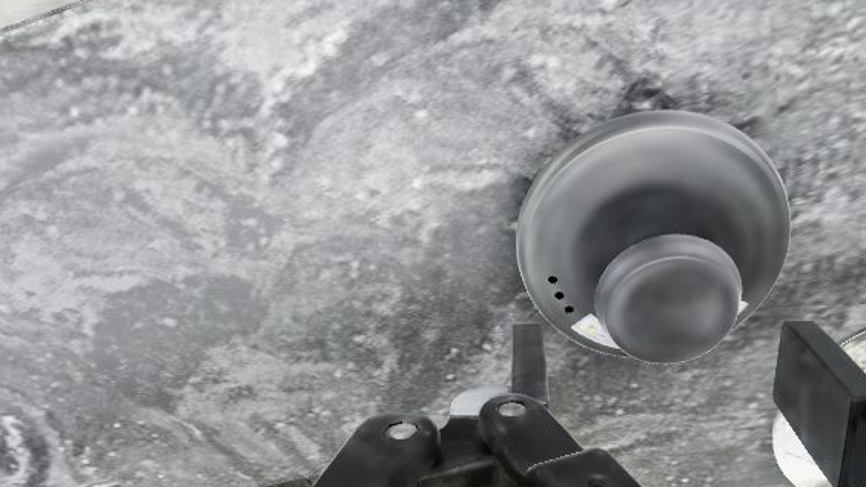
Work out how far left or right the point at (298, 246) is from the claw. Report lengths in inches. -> left: 4 in
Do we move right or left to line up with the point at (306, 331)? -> left
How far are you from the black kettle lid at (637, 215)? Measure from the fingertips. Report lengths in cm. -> 4 cm
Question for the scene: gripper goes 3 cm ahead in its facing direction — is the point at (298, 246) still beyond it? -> yes
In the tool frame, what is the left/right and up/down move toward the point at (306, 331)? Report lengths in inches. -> left: 4 in, then down: 1 in
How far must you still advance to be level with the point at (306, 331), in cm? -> 7 cm
